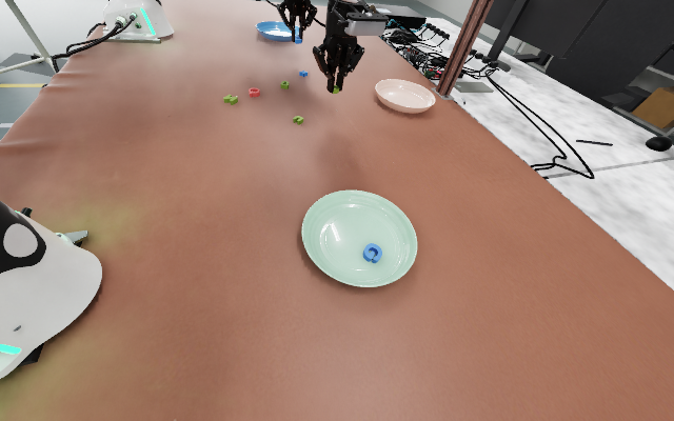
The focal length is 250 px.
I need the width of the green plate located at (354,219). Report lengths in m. 0.199
